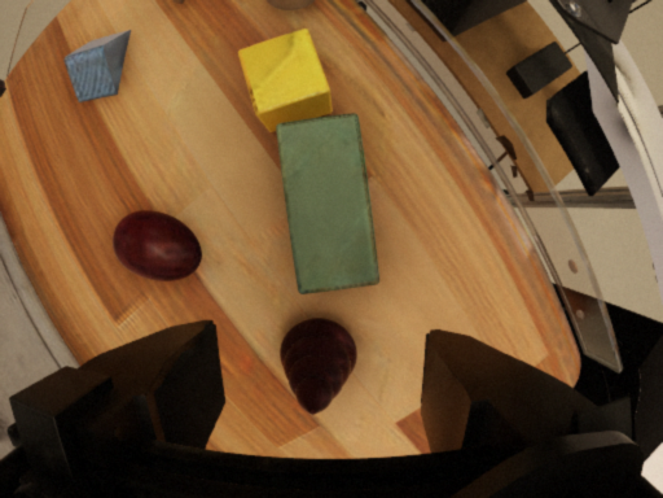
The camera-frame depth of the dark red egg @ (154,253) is 12.9cm.
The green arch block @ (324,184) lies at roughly 11.2cm from the camera.
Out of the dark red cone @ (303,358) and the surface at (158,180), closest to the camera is the dark red cone @ (303,358).
